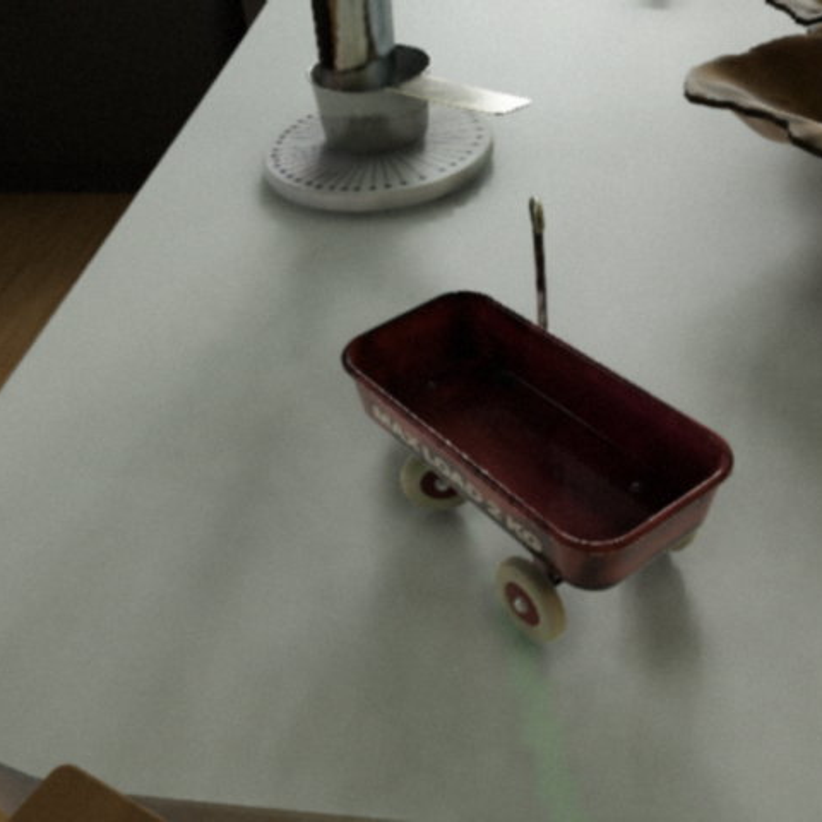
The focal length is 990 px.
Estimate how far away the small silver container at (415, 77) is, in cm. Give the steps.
True span ≈ 3.9 cm
Opposite edges: (410, 46), (426, 129)
Span in the image = √((426 − 410)² + (129 − 46)²) = 85 px
Distance from the camera = focal length × true span / span in the image = 990 × 3.9 / 85 = 45.4 cm
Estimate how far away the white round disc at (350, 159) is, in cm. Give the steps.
True span ≈ 10.0 cm
Opposite edges: (264, 166), (492, 149)
Span in the image = √((492 − 264)² + (166 − 149)²) = 229 px
Distance from the camera = focal length × true span / span in the image = 990 × 10.0 / 229 = 43.2 cm
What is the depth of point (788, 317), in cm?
32.3
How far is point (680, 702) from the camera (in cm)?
22.0
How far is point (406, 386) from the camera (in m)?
0.275
